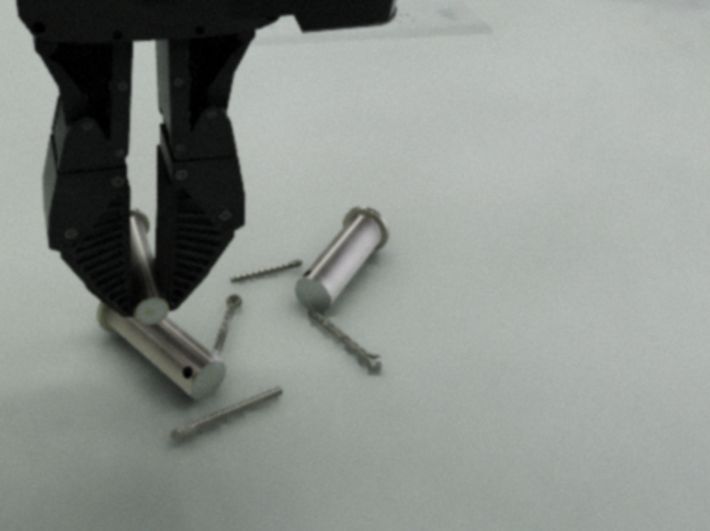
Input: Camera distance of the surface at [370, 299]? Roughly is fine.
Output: Looks like 46cm.
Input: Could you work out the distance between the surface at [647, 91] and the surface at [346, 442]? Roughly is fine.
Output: Around 44cm.
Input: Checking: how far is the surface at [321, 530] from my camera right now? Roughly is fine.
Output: Looks like 34cm.
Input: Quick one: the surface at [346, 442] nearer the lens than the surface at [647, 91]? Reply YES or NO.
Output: YES
